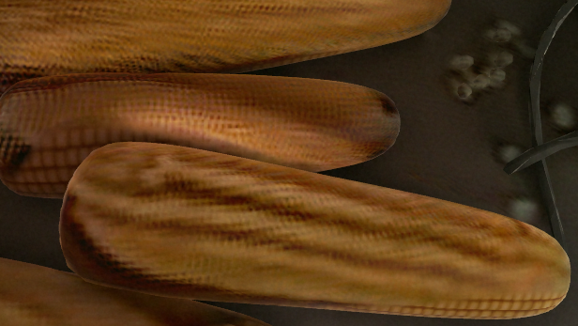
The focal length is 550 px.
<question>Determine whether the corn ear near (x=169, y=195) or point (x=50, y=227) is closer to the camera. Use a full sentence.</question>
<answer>Weighing the corn ear near (x=169, y=195) against point (x=50, y=227) for camera distance, the nearer is the corn ear near (x=169, y=195).</answer>
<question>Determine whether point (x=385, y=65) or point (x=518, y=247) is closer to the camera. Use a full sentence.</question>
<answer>Weighing point (x=385, y=65) against point (x=518, y=247) for camera distance, the nearer is point (x=518, y=247).</answer>
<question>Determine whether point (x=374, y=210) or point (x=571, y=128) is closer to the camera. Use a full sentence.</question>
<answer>Weighing point (x=374, y=210) against point (x=571, y=128) for camera distance, the nearer is point (x=374, y=210).</answer>
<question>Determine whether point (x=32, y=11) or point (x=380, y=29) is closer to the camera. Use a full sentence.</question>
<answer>Weighing point (x=32, y=11) against point (x=380, y=29) for camera distance, the nearer is point (x=32, y=11).</answer>
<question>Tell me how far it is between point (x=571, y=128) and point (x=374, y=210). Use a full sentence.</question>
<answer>The real-world distance between point (x=571, y=128) and point (x=374, y=210) is approximately 12.5 cm.</answer>
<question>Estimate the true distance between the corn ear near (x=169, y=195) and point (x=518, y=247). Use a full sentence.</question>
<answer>Point (x=518, y=247) lies at a distance from the corn ear near (x=169, y=195) of about 11.5 cm.</answer>
